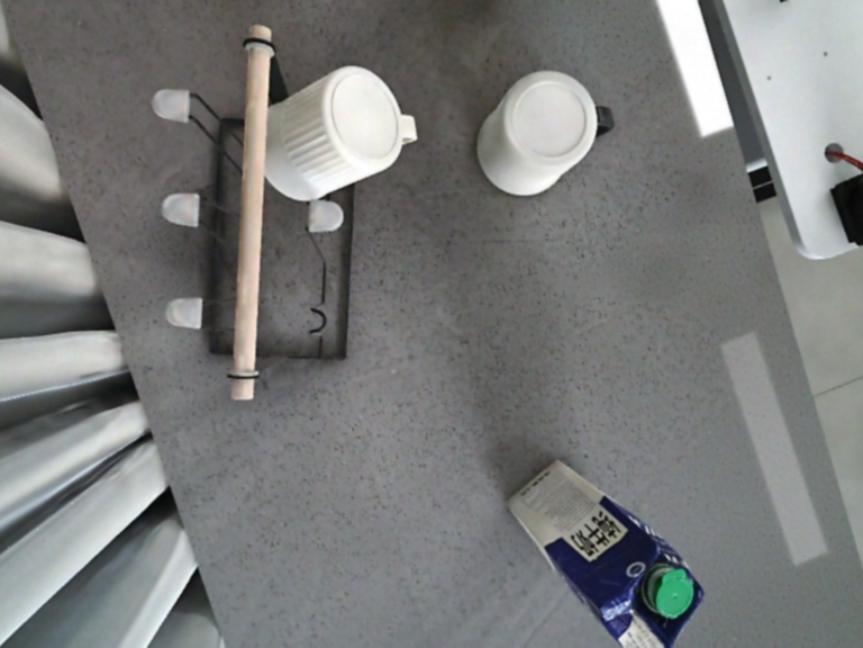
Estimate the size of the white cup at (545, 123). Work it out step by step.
Real size ≈ 11.8 cm
Opposite edges: (488, 177), (584, 87)
Size in pixels = sqrt((584 - 488)^2 + (177 - 87)^2) = 132 px
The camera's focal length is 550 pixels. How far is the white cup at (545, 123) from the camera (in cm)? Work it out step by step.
Distance from the camera = focal length * real size / size in pixels = 550 * 11.8 / 132 = 49.2 cm
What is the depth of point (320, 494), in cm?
54.3
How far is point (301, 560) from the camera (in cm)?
54.2
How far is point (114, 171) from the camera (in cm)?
52.0
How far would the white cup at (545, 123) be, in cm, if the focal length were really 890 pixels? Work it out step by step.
Distance from the camera = focal length * real size / size in pixels = 890 * 11.8 / 132 = 79.6 cm
